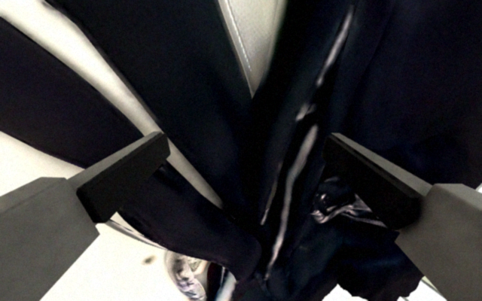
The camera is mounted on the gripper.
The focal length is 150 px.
(1) What direction, left or right, puts the gripper in line with the spot at column 228, row 199?
Solution: Left
(2) From the tips of the fingers, how far is it to the spot at column 446, row 156 (cm)?
Solution: About 40.0 cm
(3) lateral delta fingertips to the spot at column 74, row 106
Give it in cm.
Solution: Left: 10.9 cm
(4) Along the gripper's pointing direction, how far is the fingertip plane from the spot at column 228, row 199 (cm)?
Solution: About 6.1 cm
(5) What vertical jog, in the gripper's frame, puts the fingertips in line with the spot at column 228, row 199 (cm)?
Solution: Down: 9.6 cm
(6) In the wrist camera's image, what's the vertical gap between the spot at column 74, row 106 and the gripper's pointing direction (cm)?
Solution: Up: 1.5 cm
(7) After a 5.7 cm push forward along its pointing axis, is the end effector still shy of the spot at column 74, row 106? (Y/N)
Solution: N
